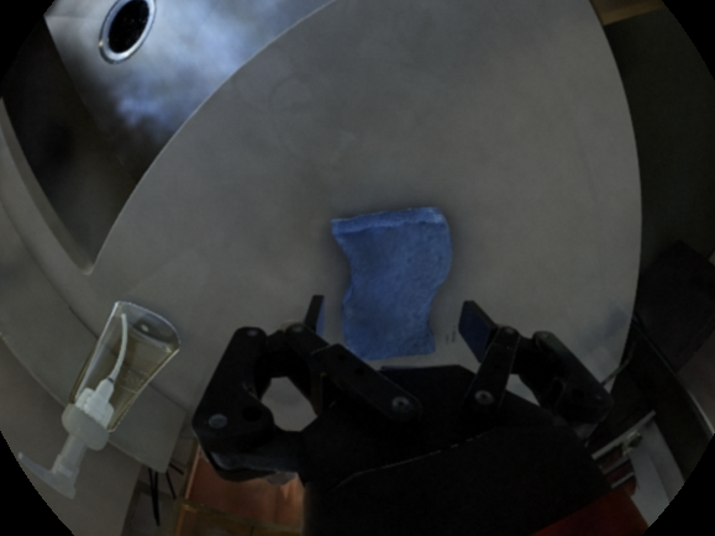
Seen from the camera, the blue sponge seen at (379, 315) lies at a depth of 18.0 cm.
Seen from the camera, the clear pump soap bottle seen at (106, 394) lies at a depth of 12.6 cm.
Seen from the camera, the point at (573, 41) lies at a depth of 9.3 cm.
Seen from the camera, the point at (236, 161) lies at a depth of 14.1 cm.
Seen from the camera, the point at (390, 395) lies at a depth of 7.1 cm.
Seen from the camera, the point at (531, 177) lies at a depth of 14.7 cm.
